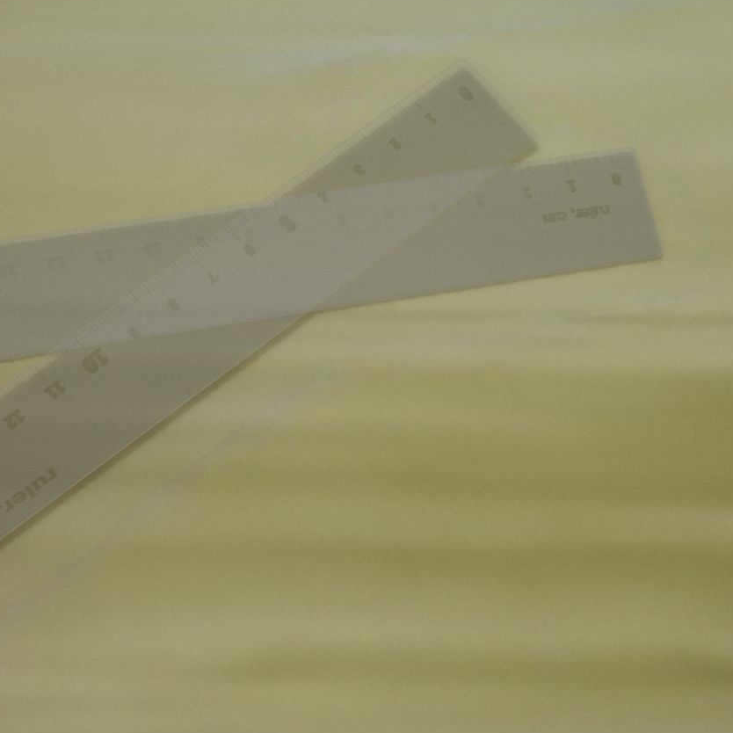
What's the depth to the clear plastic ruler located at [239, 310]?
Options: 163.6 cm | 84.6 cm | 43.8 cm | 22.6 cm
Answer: 43.8 cm
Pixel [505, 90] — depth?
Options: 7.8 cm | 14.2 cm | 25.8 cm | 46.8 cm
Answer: 46.8 cm
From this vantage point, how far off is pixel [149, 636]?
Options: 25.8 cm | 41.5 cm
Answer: 41.5 cm
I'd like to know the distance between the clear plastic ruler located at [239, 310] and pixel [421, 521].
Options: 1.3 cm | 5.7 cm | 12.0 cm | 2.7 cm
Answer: 5.7 cm
